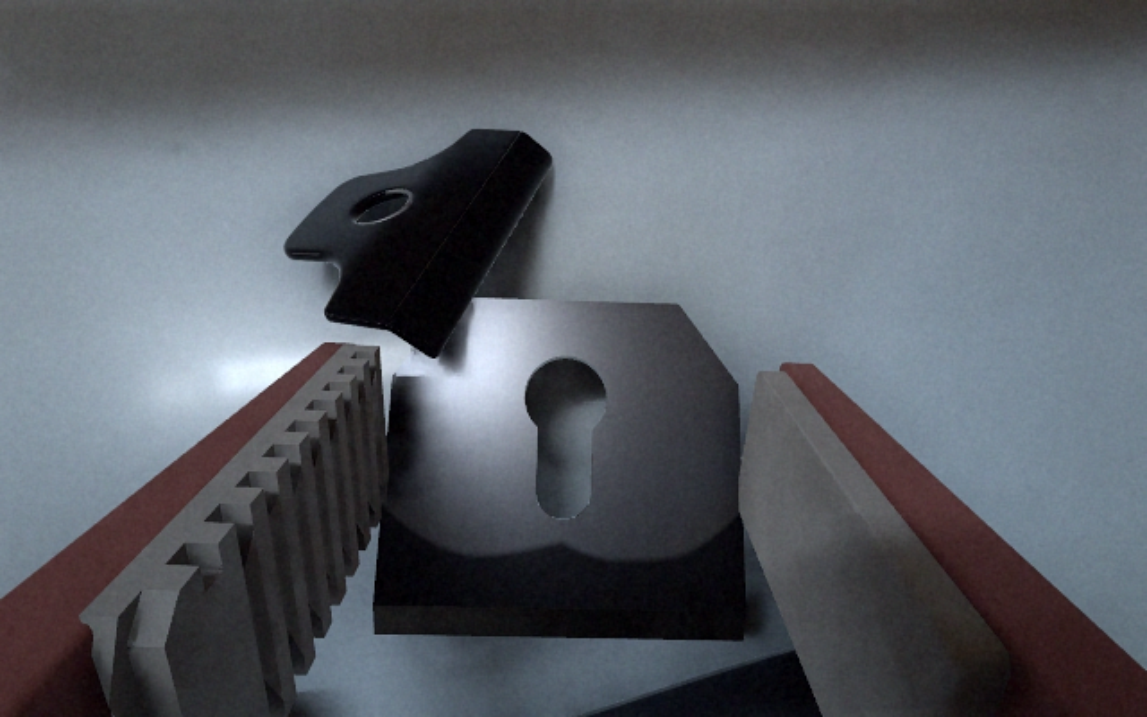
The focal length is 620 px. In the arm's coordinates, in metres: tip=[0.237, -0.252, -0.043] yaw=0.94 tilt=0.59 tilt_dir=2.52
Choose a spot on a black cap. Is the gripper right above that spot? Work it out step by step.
Black cap: pixel (389, 262)
Where the gripper would land: (565, 441)
Error right in the picture ≈ -0.023 m
Error up in the picture ≈ 0.020 m
Picture right, in the arm's axes = (cos(yaw), sin(yaw)) = (cos(0.94), sin(0.94)) = (0.590, 0.808)
Picture up, in the arm's axes = (-sin(yaw), cos(yaw)) = (-0.808, 0.590)
Move = error right × picture right + error up × picture up = -0.023 × (0.590, 0.808) + 0.020 × (-0.808, 0.590) = (-0.030, -0.007) m
New position = tip + move = (0.237, -0.252) + (-0.030, -0.007) = (0.207, -0.259) m
Length of the move = √((-0.030)² + (-0.007)²) = 0.031 m
Lined up (within 0.02 m)? 0.031 ≥ 0.02, so no
